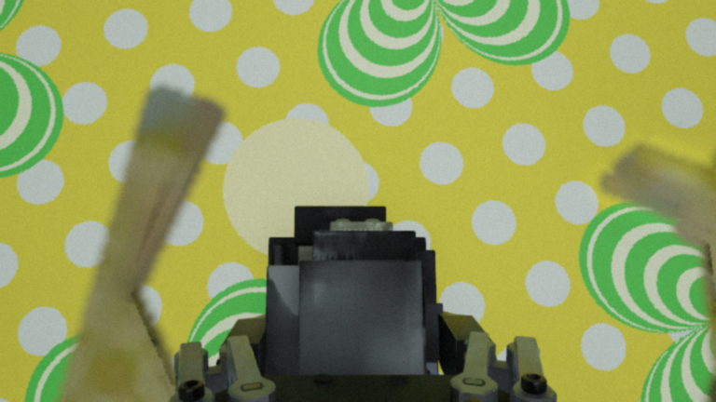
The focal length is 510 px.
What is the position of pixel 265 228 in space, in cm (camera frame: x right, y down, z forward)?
(-5.3, 1.6, 28.9)

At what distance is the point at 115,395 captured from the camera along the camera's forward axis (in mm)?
271

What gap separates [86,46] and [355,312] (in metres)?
0.244

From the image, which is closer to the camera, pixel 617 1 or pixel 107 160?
pixel 107 160

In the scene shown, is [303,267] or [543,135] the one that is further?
[543,135]

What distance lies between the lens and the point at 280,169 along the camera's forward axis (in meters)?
0.295

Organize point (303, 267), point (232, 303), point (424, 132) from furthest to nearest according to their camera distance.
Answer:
1. point (424, 132)
2. point (232, 303)
3. point (303, 267)

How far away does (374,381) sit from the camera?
13.5cm

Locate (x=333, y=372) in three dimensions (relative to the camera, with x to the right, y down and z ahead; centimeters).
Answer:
(-0.8, 5.8, 17.1)

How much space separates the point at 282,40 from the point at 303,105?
43mm

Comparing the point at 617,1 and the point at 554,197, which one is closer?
the point at 554,197

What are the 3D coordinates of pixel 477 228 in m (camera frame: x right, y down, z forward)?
(0.069, 0.016, 0.294)

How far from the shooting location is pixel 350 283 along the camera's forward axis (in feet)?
0.578

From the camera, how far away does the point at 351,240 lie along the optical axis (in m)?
0.183

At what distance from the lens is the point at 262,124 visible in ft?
0.982

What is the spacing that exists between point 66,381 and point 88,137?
13.5 centimetres

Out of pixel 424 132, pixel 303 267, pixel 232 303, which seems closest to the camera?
pixel 303 267

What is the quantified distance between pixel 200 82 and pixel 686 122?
29.5cm

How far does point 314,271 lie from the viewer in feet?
0.579

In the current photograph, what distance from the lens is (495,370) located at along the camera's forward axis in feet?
0.523

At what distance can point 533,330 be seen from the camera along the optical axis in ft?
0.938

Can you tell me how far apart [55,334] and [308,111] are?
0.610 ft

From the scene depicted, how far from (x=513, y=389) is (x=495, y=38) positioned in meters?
0.250
